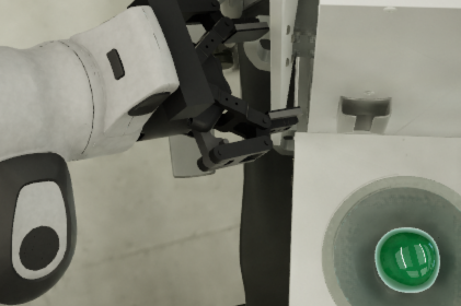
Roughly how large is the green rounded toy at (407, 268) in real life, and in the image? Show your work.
Actual size: about 6.5 cm
Edge pixels: (407, 227), (407, 292)
Size in pixels = 292 - 227 = 65 px
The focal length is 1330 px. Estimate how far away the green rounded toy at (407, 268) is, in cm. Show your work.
Distance from the camera = focal length * actual size / size in pixels = 1330 * 6.5 / 65 = 133.0 cm
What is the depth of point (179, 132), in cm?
100.9
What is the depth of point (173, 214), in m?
2.228
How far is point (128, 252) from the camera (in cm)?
222.1
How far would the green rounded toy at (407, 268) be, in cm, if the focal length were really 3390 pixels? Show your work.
Distance from the camera = focal length * actual size / size in pixels = 3390 * 6.5 / 65 = 339.0 cm
